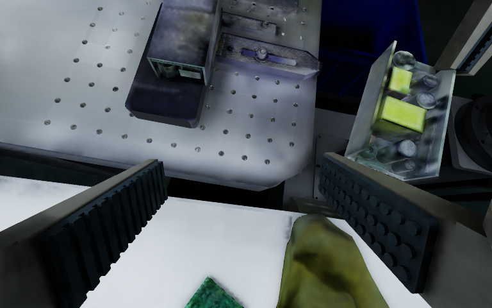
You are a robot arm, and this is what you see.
Query: Determine the displacement, expressed in the gripper frame, that brings the fingertips to the metal bar at pixel x=261, y=28. [millimetres]
Result: 25 right, 130 up, 178 forward
Query: What forward advance puts the fingertips level with the metal clamp bar at pixel x=257, y=61? [millimetres] Digits only.
Result: 149
Query: The surface at x=167, y=132 — how far ahead of the fingertips along the approach axis? [millimetres] Digits only.
Result: 107
Query: Which way should I jog the tool to line it up with the metal clamp bar at pixel x=257, y=61, left or right?
Result: right
Query: Give the fingertip-relative position of the surface at x=282, y=282, gripper frame. [millimetres]
Result: 41 right, 143 down, 60 forward
Query: Is the surface at x=87, y=128 rightward of where the gripper currently is? (Y/N)
Result: N
